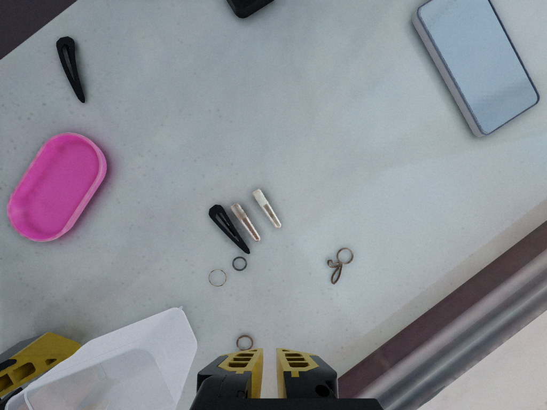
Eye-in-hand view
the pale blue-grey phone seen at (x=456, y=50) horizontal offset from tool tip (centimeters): right 20
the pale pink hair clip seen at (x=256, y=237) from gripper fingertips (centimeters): 11
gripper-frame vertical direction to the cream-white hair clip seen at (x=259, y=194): up
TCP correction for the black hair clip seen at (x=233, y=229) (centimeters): left 4 and up 10
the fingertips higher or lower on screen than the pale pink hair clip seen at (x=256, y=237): lower
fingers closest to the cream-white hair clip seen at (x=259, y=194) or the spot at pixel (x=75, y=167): cream-white hair clip seen at (x=259, y=194)
